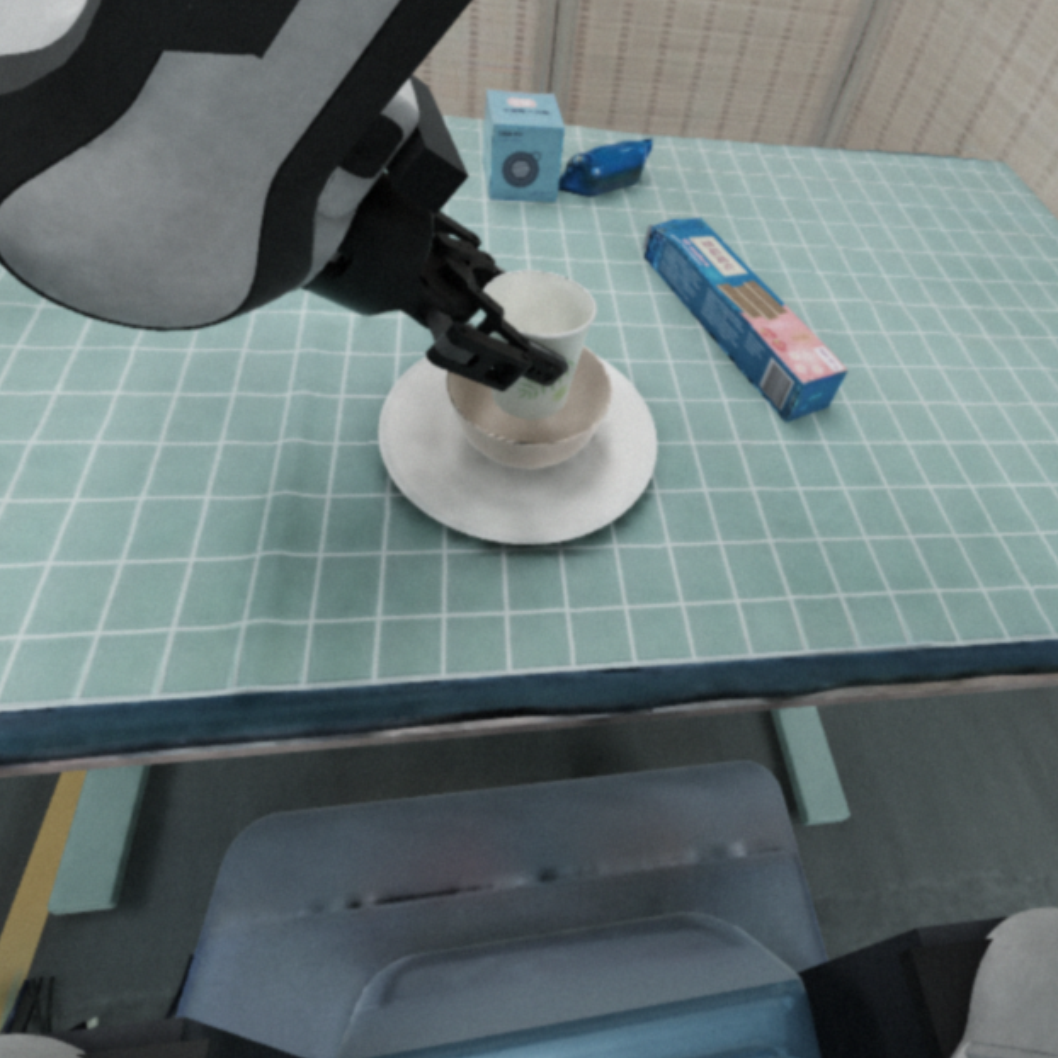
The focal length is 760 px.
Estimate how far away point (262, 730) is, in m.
0.421
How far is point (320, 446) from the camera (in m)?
0.549
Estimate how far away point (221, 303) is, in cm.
23.6
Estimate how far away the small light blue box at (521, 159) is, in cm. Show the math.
Physical size ≈ 10.6 cm
Opposite edges: (519, 200), (526, 93)
Apparent size = sqrt((526 - 519)^2 + (200 - 93)^2) = 107 px
Distance = focal length * physical size / apparent size = 760 * 10.6 / 107 = 75.3 cm
